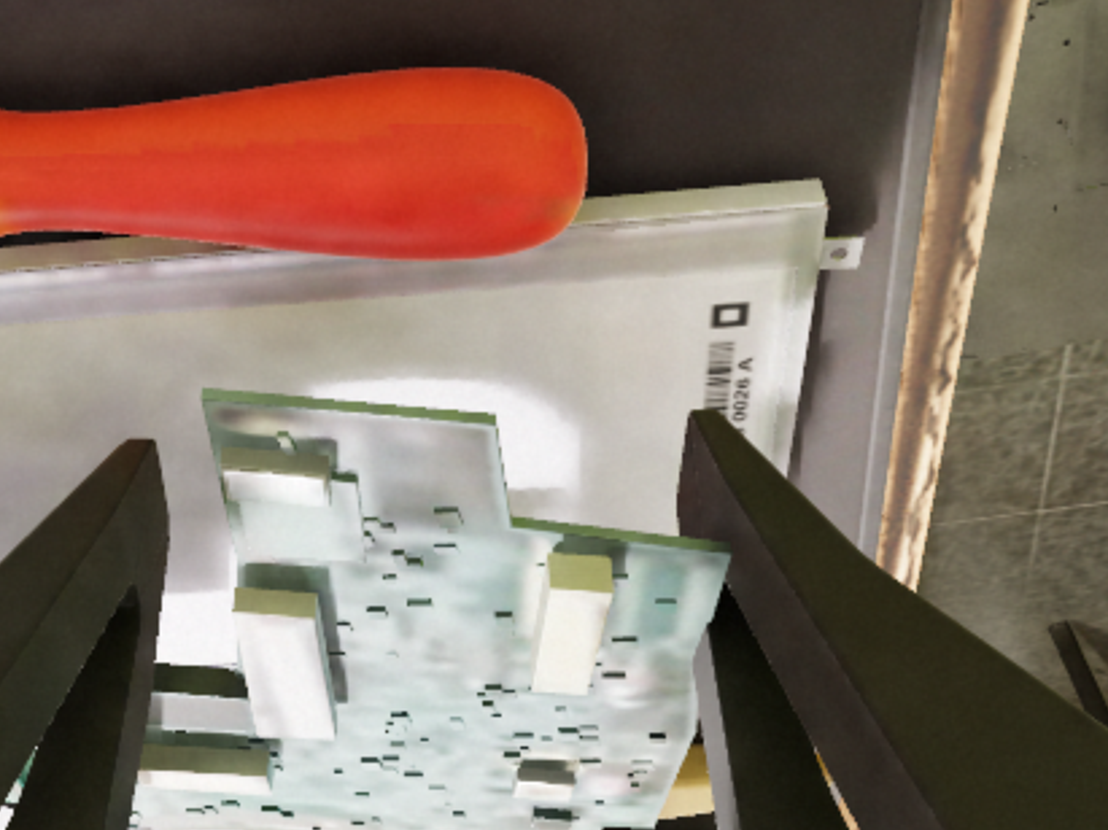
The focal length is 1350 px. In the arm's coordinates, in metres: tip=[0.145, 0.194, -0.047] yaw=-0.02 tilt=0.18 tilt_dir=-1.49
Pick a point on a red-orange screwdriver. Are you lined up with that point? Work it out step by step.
Red-orange screwdriver: at (432, 181)
Going straight down, the gripper lands at: (419, 181)
Offset right in the picture: about 0.002 m
Offset up in the picture: about 0.020 m
Picture right, in the arm's axes = (cos(yaw), sin(yaw)) = (cos(-0.02), sin(-0.02)) = (1.000, -0.020)
Picture up, in the arm's axes = (-sin(yaw), cos(yaw)) = (0.020, 1.000)
Move = offset right * picture right + offset up * picture up = 0.002 * (1.000, -0.020) + 0.020 * (0.020, 1.000) = (0.002, 0.020) m
Goal = tip + move = (0.145, 0.194) + (0.002, 0.020) = (0.147, 0.214) m
Length of the move = sqrt(0.002^2 + 0.020^2) = 0.02010 m
Lined up (within 0.02 m)? 0.02010 >= 0.02, so no
